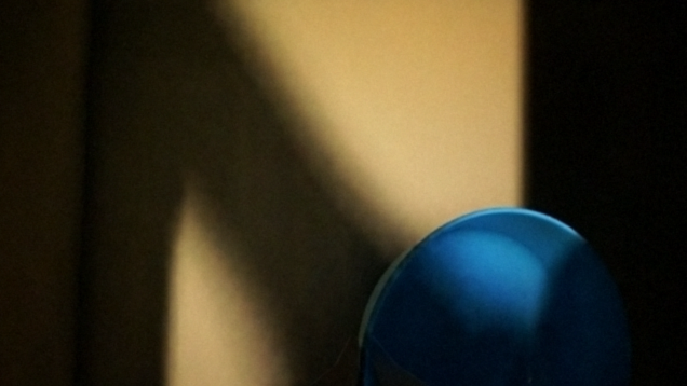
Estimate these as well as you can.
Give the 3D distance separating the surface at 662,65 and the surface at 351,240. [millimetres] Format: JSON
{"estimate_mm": 230}
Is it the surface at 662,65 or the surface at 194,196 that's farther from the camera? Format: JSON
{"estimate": "surface at 662,65"}
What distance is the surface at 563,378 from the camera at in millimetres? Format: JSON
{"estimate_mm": 187}
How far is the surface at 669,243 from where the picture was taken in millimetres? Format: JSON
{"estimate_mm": 258}
